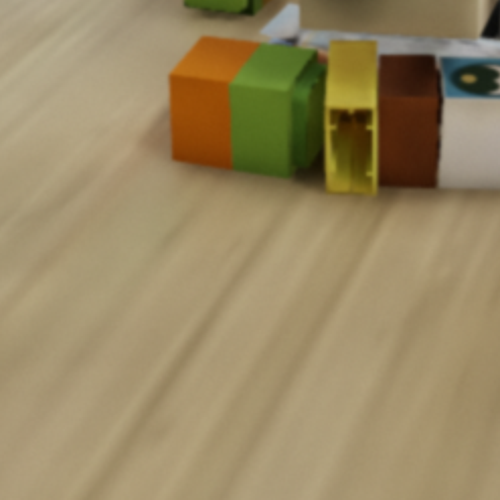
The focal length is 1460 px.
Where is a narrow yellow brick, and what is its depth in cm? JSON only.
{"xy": [361, 124], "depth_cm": 50.1}
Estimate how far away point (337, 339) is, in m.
0.393
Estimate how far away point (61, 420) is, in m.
0.370
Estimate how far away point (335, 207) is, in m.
0.455
